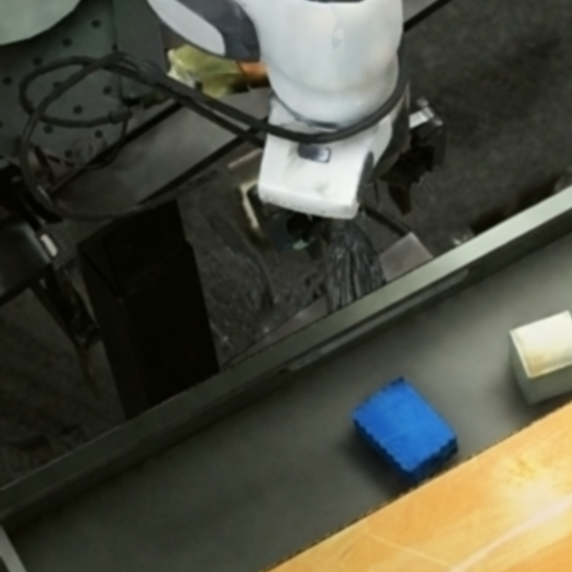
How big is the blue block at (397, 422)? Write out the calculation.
Actual size ≈ 6.9 cm
Endpoints: (372, 395), (439, 467)
Apparent size = √((439 − 372)² + (467 − 395)²) = 98 px
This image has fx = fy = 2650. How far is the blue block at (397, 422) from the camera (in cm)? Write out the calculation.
Distance from the camera = focal length × actual size / apparent size = 2650 × 6.9 / 98 = 186.6 cm
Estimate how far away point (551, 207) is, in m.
1.88
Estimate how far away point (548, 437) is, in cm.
165.5
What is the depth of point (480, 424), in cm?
188.1
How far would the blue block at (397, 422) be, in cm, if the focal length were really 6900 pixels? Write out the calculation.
Distance from the camera = focal length × actual size / apparent size = 6900 × 6.9 / 98 = 485.8 cm
